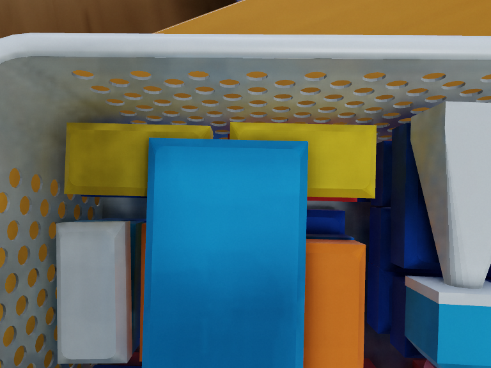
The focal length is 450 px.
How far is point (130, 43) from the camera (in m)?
0.153
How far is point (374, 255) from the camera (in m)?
0.226
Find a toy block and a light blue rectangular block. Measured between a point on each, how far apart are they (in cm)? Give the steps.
Toy block: pixel (488, 174), depth ≈ 16.2 cm
Light blue rectangular block: pixel (221, 203), depth ≈ 17.8 cm
Difference in the image plane ≈ 9.7 cm
Depth difference = 17.8 - 16.2 = 1.6 cm
Straight-line distance = √(difference in the image plane² + depth difference²) = √(9.7² + 1.6²) = 9.8 cm
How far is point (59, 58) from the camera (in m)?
0.157
